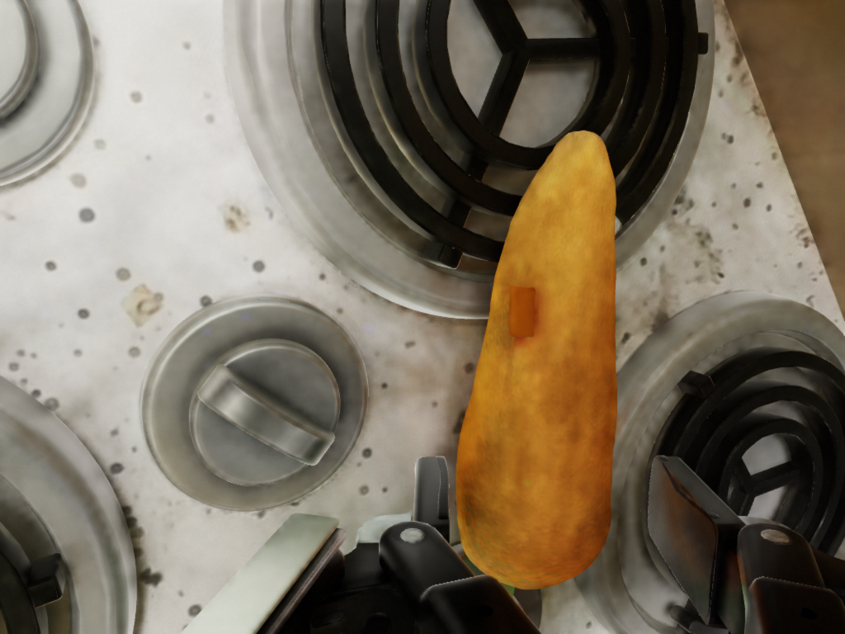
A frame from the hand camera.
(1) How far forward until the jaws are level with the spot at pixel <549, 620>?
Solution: approximately 2.8cm
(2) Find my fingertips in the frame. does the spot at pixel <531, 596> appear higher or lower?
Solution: lower
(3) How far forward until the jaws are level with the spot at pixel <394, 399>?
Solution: approximately 0.5cm
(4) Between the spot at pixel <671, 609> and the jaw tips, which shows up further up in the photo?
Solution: the jaw tips
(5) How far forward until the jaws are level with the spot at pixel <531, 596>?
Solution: approximately 1.9cm
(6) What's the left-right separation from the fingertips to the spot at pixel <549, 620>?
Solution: 0.9cm to the right
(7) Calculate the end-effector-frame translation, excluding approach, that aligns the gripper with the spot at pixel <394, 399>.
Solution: 4.0cm to the left and 2.1cm up
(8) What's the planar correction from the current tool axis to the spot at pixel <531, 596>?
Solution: 0.2cm to the right and 4.6cm down
